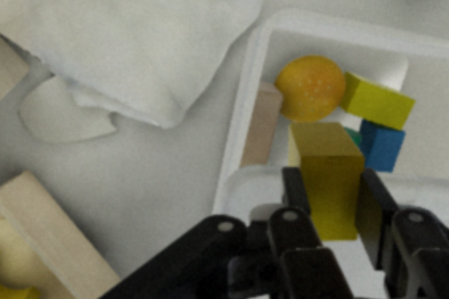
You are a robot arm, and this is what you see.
tool tip to the round orange toy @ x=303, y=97:
19 centimetres.
jaw tip to the flat off-white scrap @ x=53, y=115 distance:
25 centimetres.
